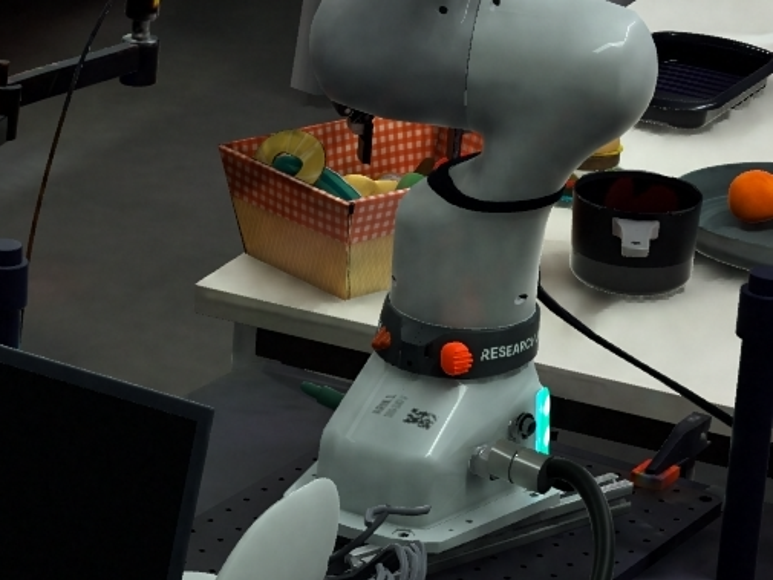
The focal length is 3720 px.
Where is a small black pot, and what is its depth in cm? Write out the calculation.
Position in the image: (637, 254)
Opposite edges: (571, 230), (696, 235)
Size in the image = √((696 − 571)² + (235 − 230)²) = 125 px
Physical size ≈ 10.8 cm
Depth = focal length × physical size ÷ size in the image = 3720 × 10.8 ÷ 125 = 321.4 cm
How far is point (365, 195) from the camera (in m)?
3.27
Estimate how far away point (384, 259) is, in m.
3.19
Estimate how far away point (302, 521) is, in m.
2.60
